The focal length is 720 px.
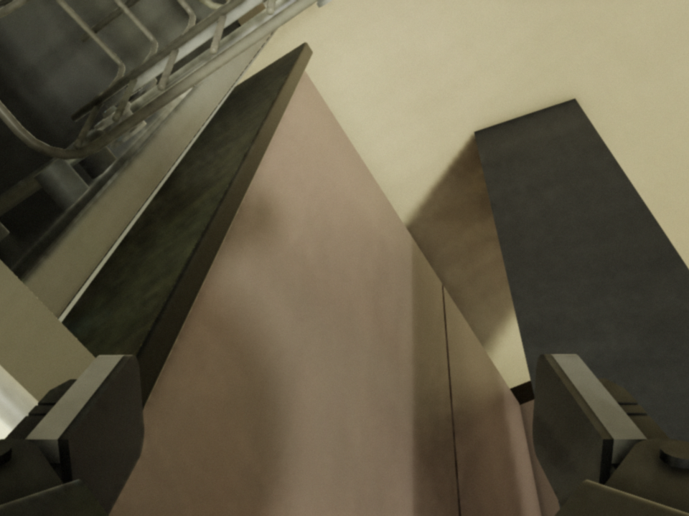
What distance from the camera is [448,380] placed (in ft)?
2.801

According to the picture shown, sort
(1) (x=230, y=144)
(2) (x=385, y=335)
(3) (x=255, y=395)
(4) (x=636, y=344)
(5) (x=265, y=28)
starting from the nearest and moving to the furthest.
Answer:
(5) (x=265, y=28) < (3) (x=255, y=395) < (4) (x=636, y=344) < (1) (x=230, y=144) < (2) (x=385, y=335)

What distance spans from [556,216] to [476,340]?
1.272ft

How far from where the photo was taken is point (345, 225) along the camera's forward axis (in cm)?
77.6

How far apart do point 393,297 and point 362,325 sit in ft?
0.445

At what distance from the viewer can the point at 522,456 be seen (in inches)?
39.61

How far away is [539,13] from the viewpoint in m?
0.931

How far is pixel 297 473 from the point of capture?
1.511 feet

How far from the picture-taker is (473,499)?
0.741 m

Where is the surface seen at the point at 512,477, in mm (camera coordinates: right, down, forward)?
(212, 277, 914)

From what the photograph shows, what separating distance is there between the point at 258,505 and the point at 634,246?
407 millimetres

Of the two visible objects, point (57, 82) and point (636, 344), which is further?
point (57, 82)

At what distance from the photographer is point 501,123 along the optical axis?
1.000 m

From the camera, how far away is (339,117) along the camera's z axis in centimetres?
101.9

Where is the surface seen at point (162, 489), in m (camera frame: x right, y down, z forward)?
(-0.087, 0.111, 0.345)

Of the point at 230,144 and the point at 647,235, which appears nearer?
the point at 647,235

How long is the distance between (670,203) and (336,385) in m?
0.694
